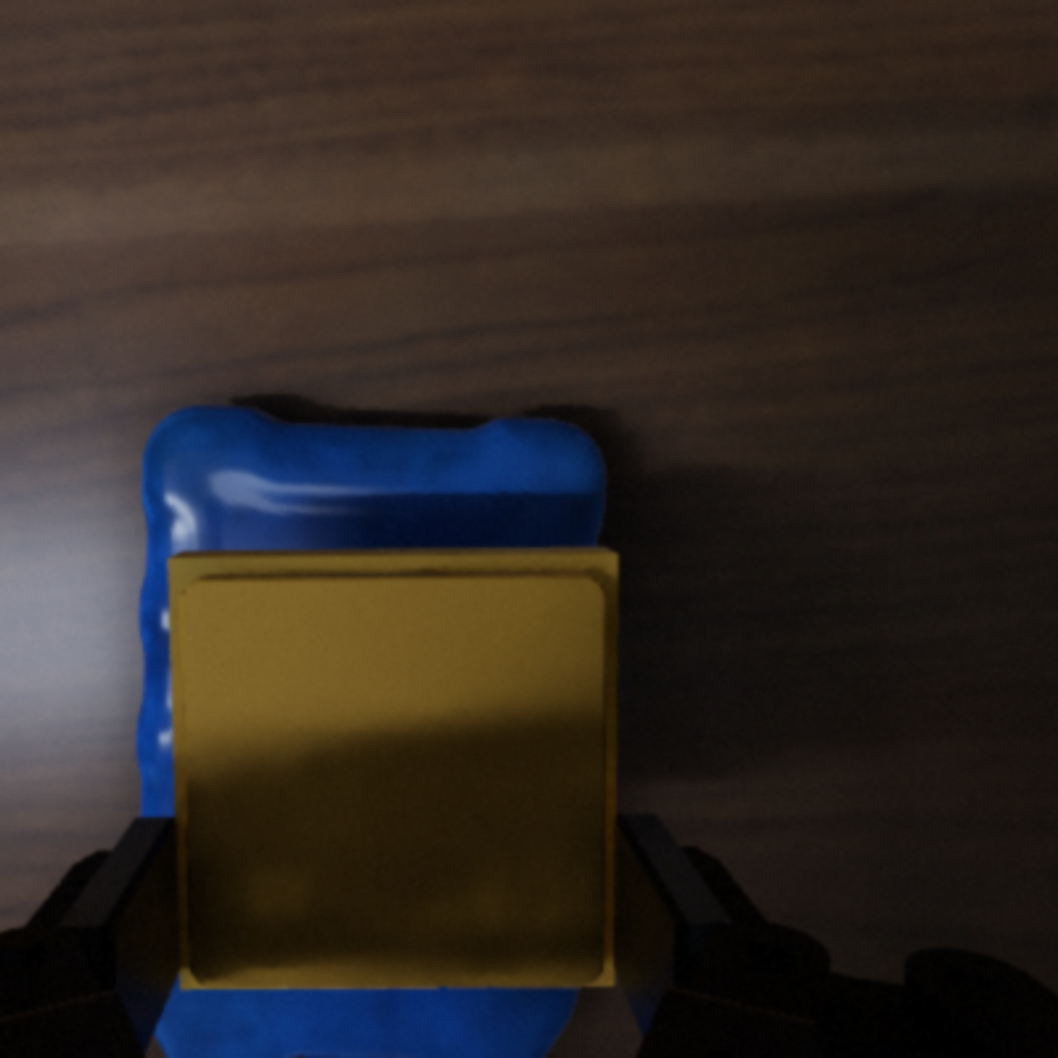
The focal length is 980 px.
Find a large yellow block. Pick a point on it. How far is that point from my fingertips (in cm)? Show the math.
Where the fingertips would meet: at (396, 880), depth ≈ 14.7 cm
Large yellow block: at (440, 771), depth ≈ 13.6 cm
Ahead = object depth − fingertip depth = 13.6 − 14.7 = -1.1 cm
Right of the fingertips ≈ 0.6 cm
Down from the fingertips ≈ -1.9 cm
Straight-line distance = √(ahead² + right² + down²) = √((-1.1)² + 0.6² + (-1.9)²) = 2.3 cm
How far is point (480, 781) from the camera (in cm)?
13.6
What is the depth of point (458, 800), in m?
0.137
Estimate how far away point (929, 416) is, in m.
0.205
